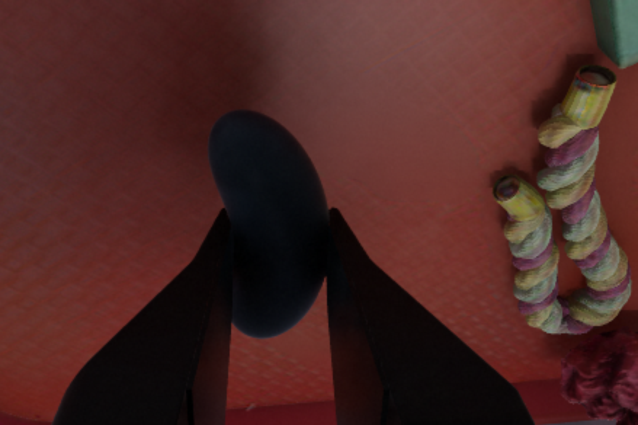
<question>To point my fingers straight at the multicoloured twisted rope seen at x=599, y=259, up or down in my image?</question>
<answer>Down in the wrist-cam view.</answer>
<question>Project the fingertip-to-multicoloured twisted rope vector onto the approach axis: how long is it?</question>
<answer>The multicoloured twisted rope is 6.3 centimetres ahead.</answer>
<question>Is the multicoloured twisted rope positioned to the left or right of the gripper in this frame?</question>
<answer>Pretty sure it's right.</answer>
